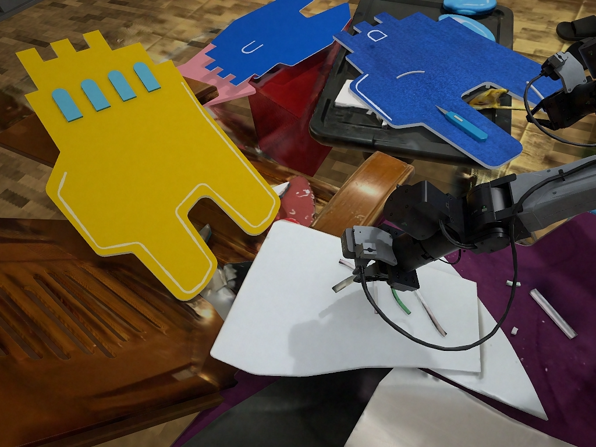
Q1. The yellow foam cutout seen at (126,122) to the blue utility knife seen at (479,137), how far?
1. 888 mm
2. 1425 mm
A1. 1.

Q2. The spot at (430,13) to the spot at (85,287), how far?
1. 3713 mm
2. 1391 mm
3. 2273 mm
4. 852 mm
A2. 2.

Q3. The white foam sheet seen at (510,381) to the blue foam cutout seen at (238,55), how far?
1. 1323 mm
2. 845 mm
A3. 1.

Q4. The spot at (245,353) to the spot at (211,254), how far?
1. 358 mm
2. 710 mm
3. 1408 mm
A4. 1.

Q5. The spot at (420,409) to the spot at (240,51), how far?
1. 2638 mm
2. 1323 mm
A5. 2.

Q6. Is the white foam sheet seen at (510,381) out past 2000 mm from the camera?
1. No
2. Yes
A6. 1.

